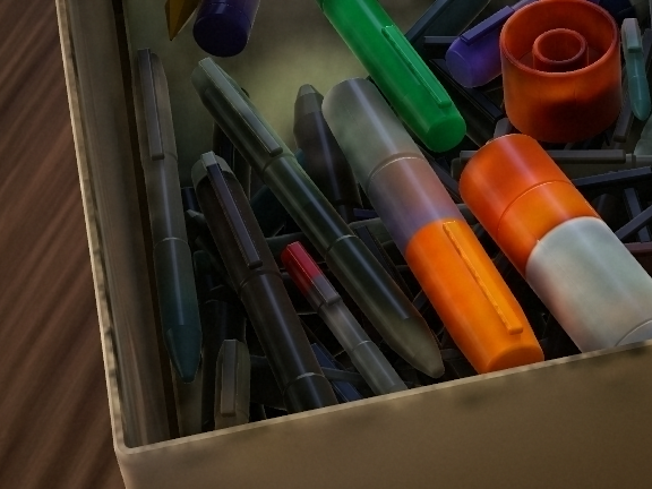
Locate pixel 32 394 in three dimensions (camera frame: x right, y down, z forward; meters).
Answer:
(-0.066, 0.034, 0.557)

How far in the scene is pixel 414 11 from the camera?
0.600 meters

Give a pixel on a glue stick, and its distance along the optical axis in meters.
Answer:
(560, 275), 0.491 meters

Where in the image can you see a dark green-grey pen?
(414, 328)

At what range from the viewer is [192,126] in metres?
0.581

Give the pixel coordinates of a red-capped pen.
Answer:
[299, 268]

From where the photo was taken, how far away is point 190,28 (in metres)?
0.605

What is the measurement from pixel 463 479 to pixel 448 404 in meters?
0.021

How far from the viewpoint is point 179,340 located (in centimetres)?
50.3

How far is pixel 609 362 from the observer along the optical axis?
410 millimetres

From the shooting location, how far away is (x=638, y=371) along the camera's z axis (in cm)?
41.3

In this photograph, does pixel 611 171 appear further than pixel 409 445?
Yes

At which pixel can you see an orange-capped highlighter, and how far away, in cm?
(357, 131), 53.2 cm

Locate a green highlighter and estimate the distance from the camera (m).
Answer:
[418, 106], 0.539 m

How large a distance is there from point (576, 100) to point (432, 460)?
134 millimetres

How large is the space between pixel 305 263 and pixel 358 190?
0.039 m

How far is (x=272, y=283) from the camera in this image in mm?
509

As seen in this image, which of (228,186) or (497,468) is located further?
(228,186)

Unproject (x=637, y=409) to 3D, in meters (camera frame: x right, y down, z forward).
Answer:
(0.053, 0.028, 0.420)

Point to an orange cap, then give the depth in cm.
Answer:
(540, 76), 52.7 cm

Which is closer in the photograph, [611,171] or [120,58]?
[611,171]

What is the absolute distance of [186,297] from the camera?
1.677 feet

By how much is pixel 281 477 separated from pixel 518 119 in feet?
0.491
